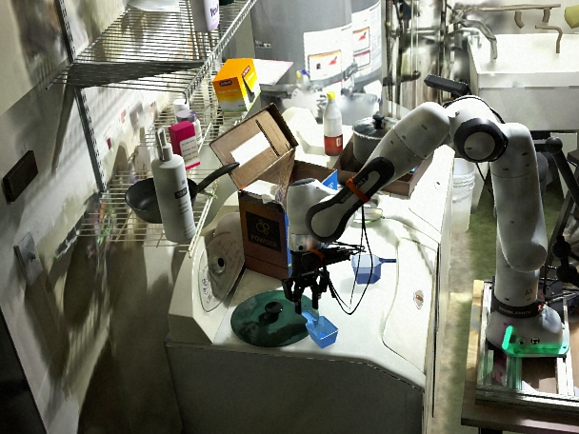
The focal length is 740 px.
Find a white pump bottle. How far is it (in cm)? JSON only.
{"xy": [162, 170], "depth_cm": 172.8}
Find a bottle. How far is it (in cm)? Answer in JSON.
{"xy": [333, 133], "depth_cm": 278.0}
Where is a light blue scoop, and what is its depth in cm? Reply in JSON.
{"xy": [329, 331], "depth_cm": 194.6}
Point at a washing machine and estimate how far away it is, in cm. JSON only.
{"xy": [401, 325], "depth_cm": 203.1}
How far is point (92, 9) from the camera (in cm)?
200.7
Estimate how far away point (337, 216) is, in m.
1.74
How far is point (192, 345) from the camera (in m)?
1.98
